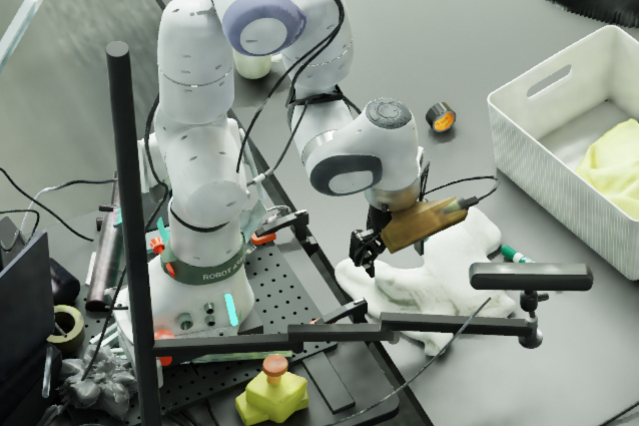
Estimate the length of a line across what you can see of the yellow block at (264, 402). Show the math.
Real span ≈ 10.9 cm
Endpoints: (244, 422), (294, 374)
Span in the image = √((294 - 244)² + (422 - 374)²) = 69 px
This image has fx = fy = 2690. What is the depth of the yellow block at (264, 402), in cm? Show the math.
Distance from the camera = focal length × real span / span in the image = 2690 × 10.9 / 69 = 424.9 cm
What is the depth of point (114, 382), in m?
4.209
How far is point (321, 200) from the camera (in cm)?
459.2
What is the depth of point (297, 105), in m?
4.141
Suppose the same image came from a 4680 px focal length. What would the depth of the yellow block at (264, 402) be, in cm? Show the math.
Distance from the camera = focal length × real span / span in the image = 4680 × 10.9 / 69 = 739.3 cm
